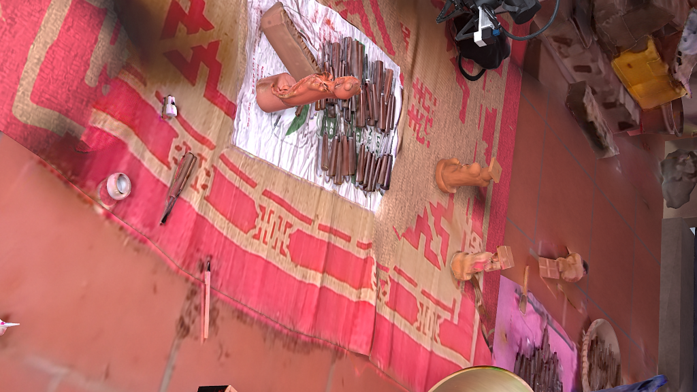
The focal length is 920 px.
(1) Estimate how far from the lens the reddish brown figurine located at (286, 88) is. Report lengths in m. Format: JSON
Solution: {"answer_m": 2.1}
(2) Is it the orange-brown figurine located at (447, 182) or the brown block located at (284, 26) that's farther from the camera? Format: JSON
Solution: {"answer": "orange-brown figurine"}
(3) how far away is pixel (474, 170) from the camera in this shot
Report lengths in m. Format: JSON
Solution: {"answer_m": 2.7}
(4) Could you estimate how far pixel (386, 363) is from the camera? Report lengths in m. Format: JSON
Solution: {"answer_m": 2.4}
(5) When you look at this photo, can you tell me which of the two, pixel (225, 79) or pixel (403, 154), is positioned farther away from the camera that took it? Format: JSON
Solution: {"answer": "pixel (403, 154)"}
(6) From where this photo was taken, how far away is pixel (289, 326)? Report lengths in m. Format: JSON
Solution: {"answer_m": 2.1}
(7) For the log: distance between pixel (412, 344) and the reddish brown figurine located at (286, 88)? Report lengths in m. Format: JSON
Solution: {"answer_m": 0.9}
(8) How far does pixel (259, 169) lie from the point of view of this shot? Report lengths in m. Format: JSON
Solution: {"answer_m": 2.1}
